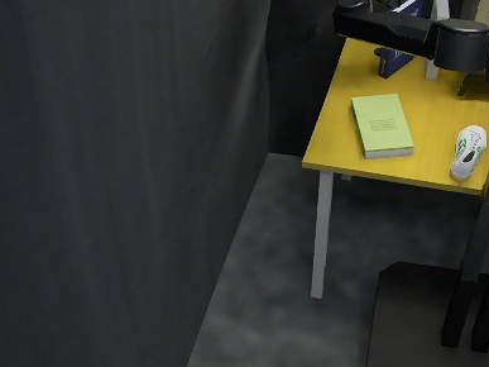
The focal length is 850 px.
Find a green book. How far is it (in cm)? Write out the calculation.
Pixel: (377, 120)
Endpoints: (357, 132), (405, 120)
Size in the image = sqrt((405 - 357)**2 + (132 - 120)**2) = 49 px
Physical size ~ 16.6 cm
Distance from the camera = focal length * physical size / size in the image = 850 * 16.6 / 49 = 288.0 cm
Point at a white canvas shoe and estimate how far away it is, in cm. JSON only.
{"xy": [473, 149], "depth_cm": 265.7}
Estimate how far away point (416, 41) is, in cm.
219.9
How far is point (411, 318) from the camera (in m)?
2.921
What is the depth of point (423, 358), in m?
2.812
